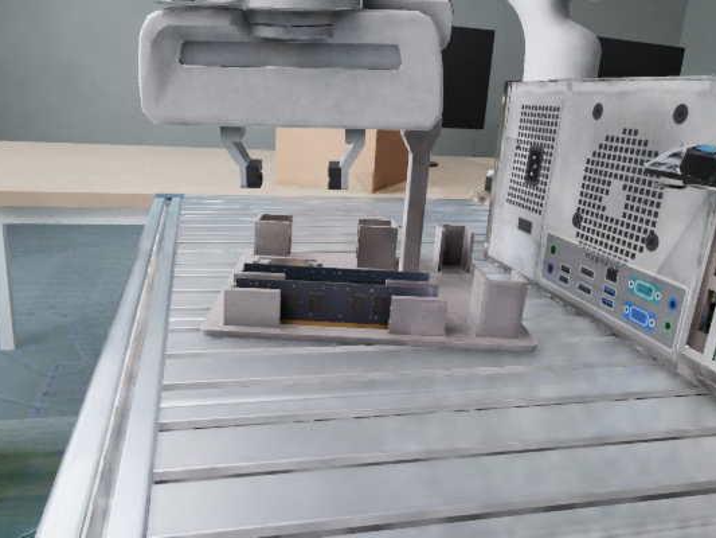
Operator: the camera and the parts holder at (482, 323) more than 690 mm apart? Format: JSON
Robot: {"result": false}
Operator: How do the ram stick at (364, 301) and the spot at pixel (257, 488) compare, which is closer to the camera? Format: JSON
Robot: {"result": "spot at pixel (257, 488)"}
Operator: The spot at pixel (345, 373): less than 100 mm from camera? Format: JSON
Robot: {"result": false}
